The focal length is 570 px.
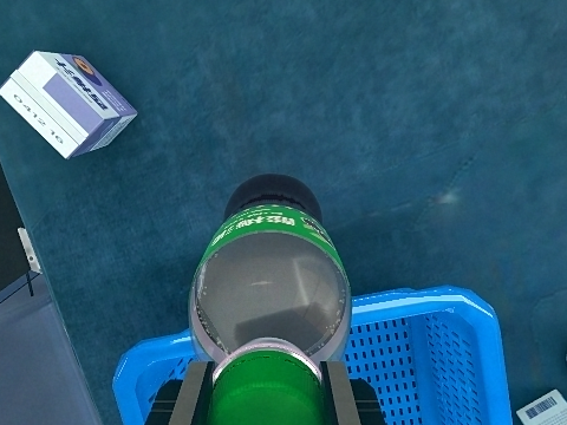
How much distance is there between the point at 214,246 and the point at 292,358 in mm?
78

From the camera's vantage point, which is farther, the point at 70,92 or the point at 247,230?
the point at 70,92

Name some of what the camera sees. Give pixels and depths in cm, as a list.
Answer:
- drink bottle (264,296): 17.8 cm
- blue basket (448,300): 37.6 cm

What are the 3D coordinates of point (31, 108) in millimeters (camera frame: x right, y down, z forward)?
(-167, -69, 375)

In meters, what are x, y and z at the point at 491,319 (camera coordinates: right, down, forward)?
(0.138, 0.071, 0.378)

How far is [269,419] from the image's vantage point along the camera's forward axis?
0.136m

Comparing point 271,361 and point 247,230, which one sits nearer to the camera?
point 271,361

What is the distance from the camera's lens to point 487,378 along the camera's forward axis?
38.8 centimetres

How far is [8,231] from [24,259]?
38mm

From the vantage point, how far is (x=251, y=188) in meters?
0.328

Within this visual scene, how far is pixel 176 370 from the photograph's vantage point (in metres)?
0.458

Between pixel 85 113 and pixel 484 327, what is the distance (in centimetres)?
30.0

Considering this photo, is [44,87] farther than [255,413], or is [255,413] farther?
[44,87]

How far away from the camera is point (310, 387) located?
14.3 centimetres

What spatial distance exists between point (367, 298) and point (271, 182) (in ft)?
0.360

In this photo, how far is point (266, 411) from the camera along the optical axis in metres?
0.136

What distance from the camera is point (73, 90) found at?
37.2 cm

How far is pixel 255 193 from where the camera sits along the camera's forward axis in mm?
318
